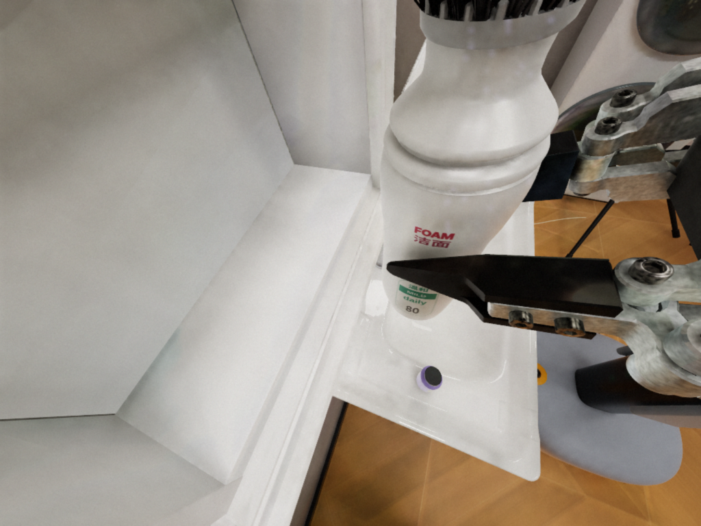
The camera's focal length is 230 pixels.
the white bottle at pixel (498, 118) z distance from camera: 4.4 cm
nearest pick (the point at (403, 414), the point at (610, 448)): The point at (403, 414)
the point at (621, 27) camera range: 102.1 cm
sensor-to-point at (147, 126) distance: 13.1 cm
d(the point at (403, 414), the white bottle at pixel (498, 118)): 58.2 cm
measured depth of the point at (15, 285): 10.2 cm
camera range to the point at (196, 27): 14.2 cm
